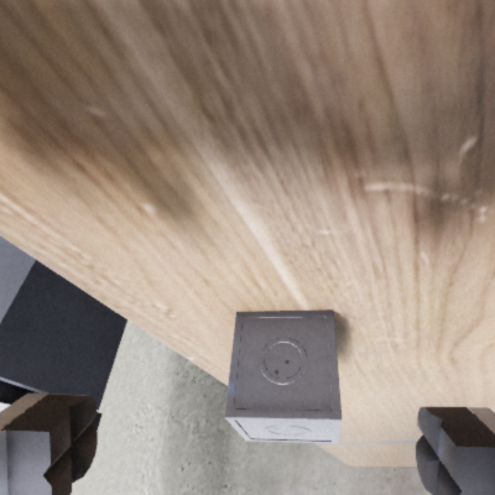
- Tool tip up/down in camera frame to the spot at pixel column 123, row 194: up
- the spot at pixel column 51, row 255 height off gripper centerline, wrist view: up: 3.3 cm
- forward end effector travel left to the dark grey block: 8.6 cm
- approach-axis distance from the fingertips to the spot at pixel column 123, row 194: 4.6 cm
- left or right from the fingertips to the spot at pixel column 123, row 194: left
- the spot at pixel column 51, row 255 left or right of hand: left
